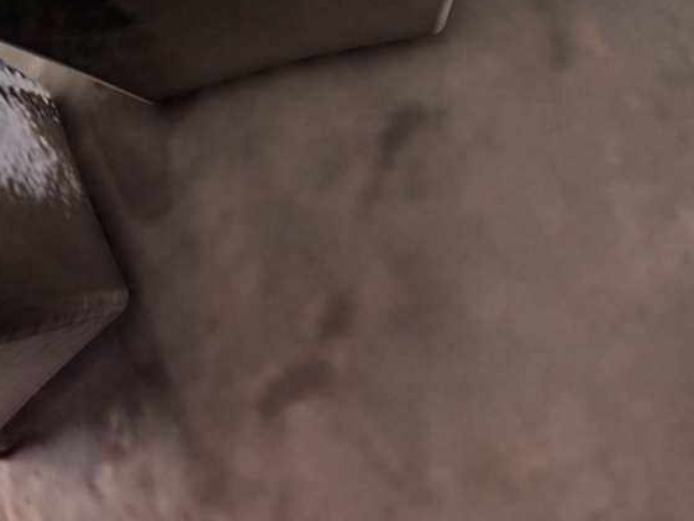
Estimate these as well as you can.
Relative to the camera, pixel <43, 261> sits at a depth of 10 centimetres.
Between pixel <50, 163> and pixel <94, 1>, the more distant from the lens is pixel <50, 163>.
Pixel <50, 32> lies at roughly 9 centimetres from the camera.
The depth of pixel <52, 248> is 11 centimetres.
The distance from the camera to pixel <241, 16> is 11 centimetres.
The actual distance between pixel <50, 163> and pixel <241, 16> is close to 7 centimetres.
The range from the camera to pixel <11, 412> is 14 centimetres.
